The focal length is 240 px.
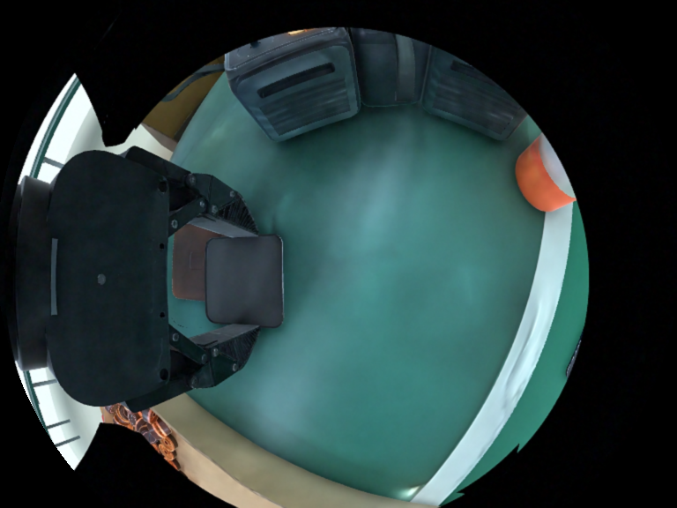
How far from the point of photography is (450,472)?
5.34 inches

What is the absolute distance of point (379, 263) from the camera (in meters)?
0.169

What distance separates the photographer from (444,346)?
155mm

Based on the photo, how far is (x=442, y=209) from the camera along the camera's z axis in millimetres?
166

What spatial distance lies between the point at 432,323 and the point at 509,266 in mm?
78

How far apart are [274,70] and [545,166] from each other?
193mm

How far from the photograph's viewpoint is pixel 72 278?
0.031 meters

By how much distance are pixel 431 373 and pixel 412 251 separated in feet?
0.311

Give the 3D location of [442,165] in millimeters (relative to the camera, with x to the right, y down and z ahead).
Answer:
(84, -72, 169)

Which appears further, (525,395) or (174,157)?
(174,157)

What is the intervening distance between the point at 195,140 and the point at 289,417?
0.988 ft

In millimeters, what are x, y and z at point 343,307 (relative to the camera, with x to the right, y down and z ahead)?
(4, 39, 170)

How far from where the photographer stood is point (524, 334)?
0.469 ft

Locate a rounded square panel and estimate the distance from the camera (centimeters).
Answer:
(230,283), 18.2 centimeters

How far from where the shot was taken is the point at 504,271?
15.3 cm

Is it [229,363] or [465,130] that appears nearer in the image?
[229,363]

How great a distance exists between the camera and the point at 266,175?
192mm

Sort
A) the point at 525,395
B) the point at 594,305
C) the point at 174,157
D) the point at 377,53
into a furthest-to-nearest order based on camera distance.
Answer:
the point at 174,157 > the point at 525,395 > the point at 377,53 > the point at 594,305
